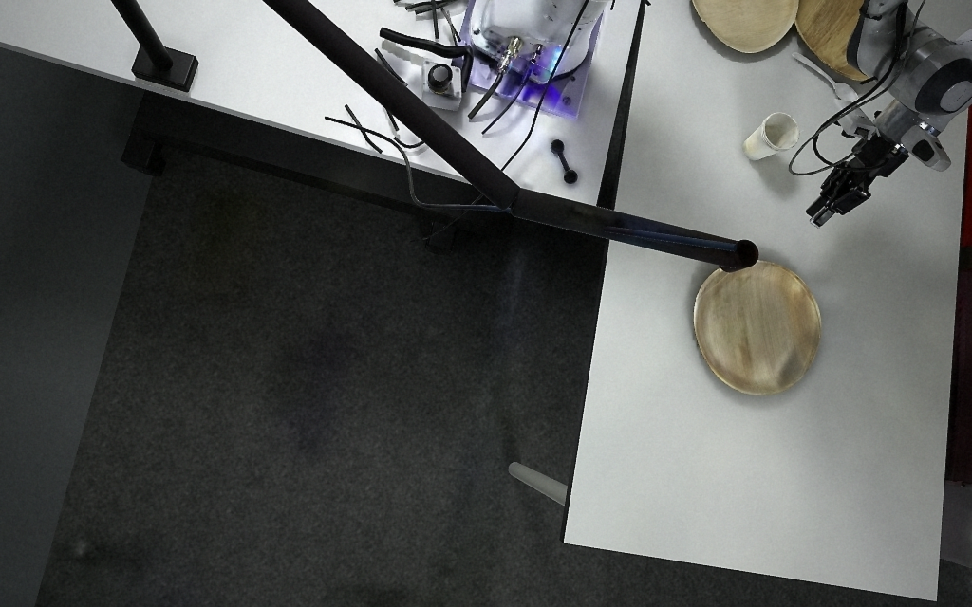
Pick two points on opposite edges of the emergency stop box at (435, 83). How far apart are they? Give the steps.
Real size ≈ 7.2 cm
Endpoints: (420, 81), (461, 89)
Size in pixels = √((461 - 420)² + (89 - 81)²) = 42 px
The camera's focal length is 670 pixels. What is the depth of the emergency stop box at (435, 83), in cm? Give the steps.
Depth = focal length · real size / size in pixels = 670 · 7.2 / 42 = 114.9 cm
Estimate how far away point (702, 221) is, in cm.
130.4
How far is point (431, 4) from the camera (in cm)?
123.9
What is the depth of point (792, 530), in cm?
124.9
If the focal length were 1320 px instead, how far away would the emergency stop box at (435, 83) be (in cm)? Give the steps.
Depth = focal length · real size / size in pixels = 1320 · 7.2 / 42 = 226.3 cm
